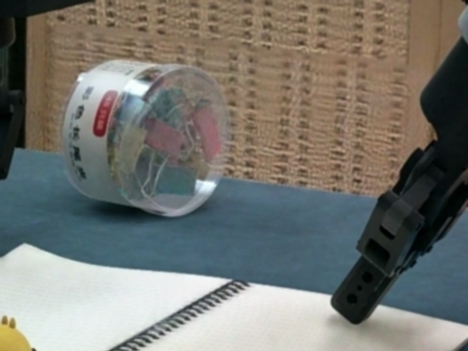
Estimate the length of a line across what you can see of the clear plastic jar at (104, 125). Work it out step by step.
Actual size ~ 9.4 cm
Edges: (93, 198), (115, 59)
Size in pixels = sqrt((115 - 93)**2 + (198 - 59)**2) = 141 px
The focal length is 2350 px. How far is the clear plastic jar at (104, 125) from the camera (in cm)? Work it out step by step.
Depth = focal length * actual size / size in pixels = 2350 * 9.4 / 141 = 156.7 cm
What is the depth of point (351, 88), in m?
2.312
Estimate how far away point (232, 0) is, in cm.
236.2
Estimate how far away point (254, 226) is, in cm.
156.0
